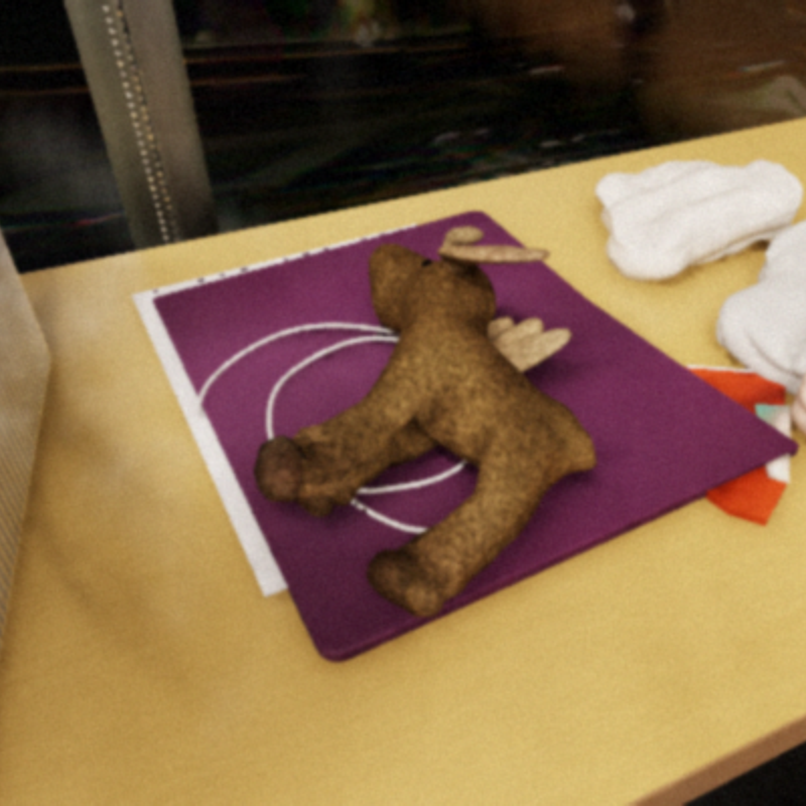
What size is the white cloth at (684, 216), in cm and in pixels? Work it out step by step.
Physical size ~ 13.9 cm
Opposite edges: (608, 232), (803, 192)
Size in the image = sqrt((803 - 608)**2 + (232 - 192)**2) = 199 px
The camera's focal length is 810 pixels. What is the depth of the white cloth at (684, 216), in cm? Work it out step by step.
Depth = focal length * physical size / size in the image = 810 * 13.9 / 199 = 56.6 cm
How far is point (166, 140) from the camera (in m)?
0.57
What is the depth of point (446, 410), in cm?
36.8
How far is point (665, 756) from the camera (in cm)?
30.1
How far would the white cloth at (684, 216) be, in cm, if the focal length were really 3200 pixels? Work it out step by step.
Depth = focal length * physical size / size in the image = 3200 * 13.9 / 199 = 223.5 cm
